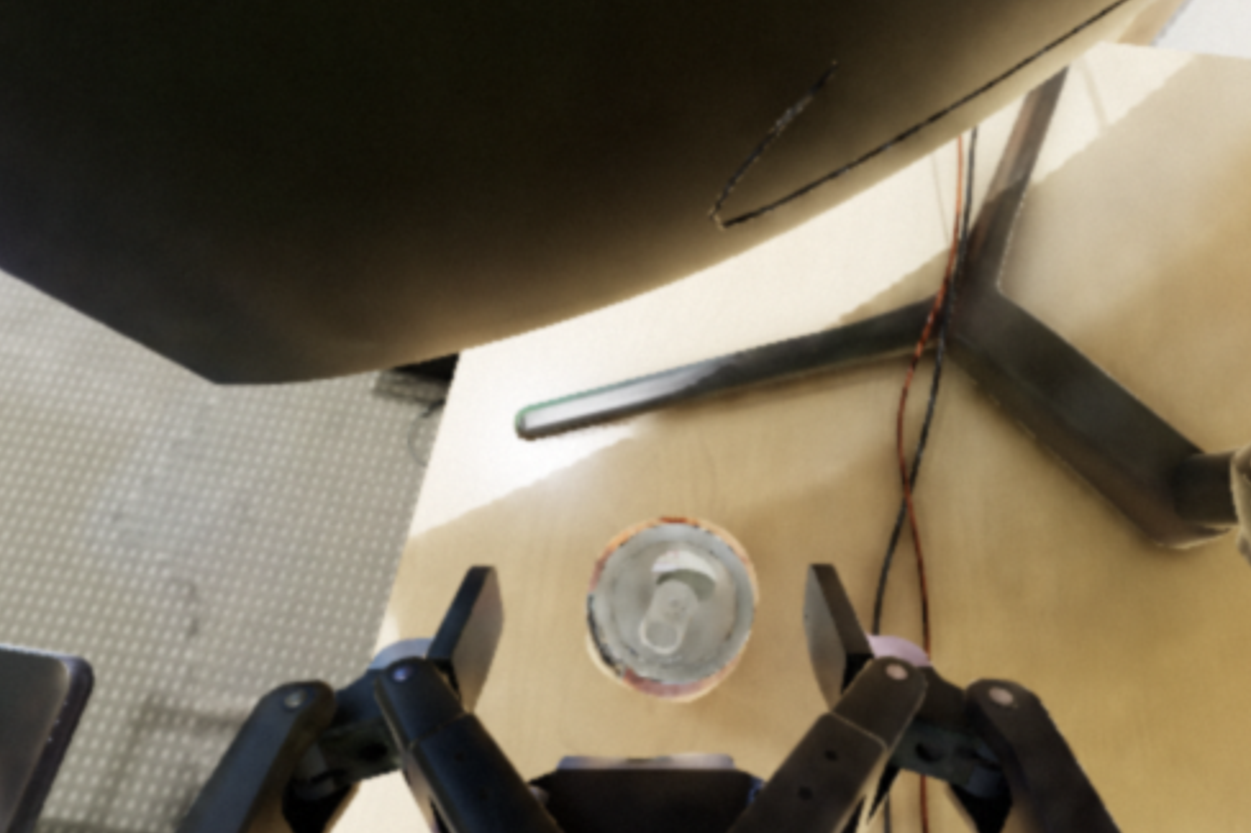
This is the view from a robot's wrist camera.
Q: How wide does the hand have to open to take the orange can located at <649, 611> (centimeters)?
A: 5.9
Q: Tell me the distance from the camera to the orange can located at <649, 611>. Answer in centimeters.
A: 19.4
